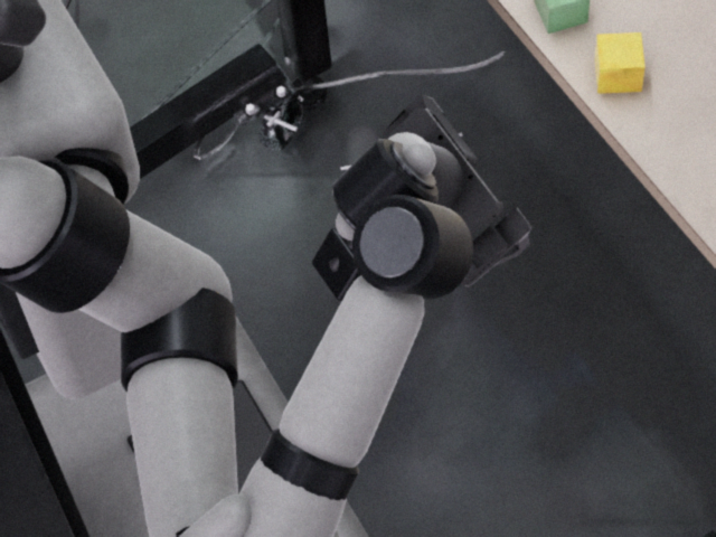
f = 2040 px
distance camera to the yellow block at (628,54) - 6 ft
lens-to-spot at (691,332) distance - 8 ft
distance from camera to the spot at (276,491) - 4 ft
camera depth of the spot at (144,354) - 5 ft
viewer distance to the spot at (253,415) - 8 ft
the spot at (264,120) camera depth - 9 ft
